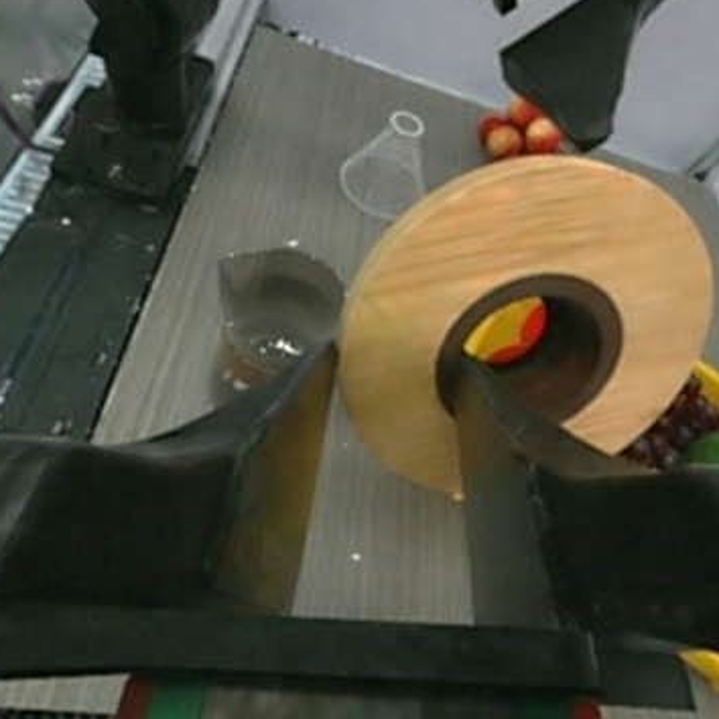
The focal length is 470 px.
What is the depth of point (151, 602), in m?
0.050
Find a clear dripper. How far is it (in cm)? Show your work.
Position in the image: (399, 167)
Edges: (357, 206), (418, 146)
Span in the image = √((418 - 357)² + (206 - 146)²) = 86 px
True span ≈ 8.5 cm
Depth = focal length · true span / span in the image = 470 · 8.5 / 86 = 46.5 cm
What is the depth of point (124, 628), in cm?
2.9
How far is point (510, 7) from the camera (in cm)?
23.1
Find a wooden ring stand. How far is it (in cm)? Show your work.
Position in the image: (648, 271)
Edges: (337, 363), (710, 269)
Span in the image = √((710 - 337)² + (363 - 269)²) = 385 px
True span ≈ 11.5 cm
Depth = focal length · true span / span in the image = 470 · 11.5 / 385 = 14.0 cm
